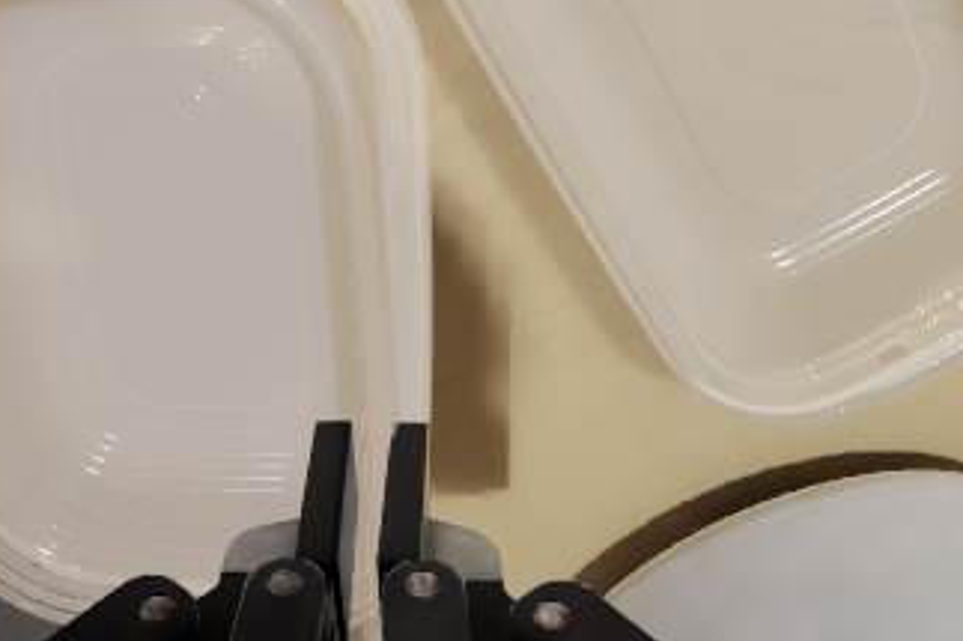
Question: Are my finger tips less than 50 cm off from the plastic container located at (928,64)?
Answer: yes

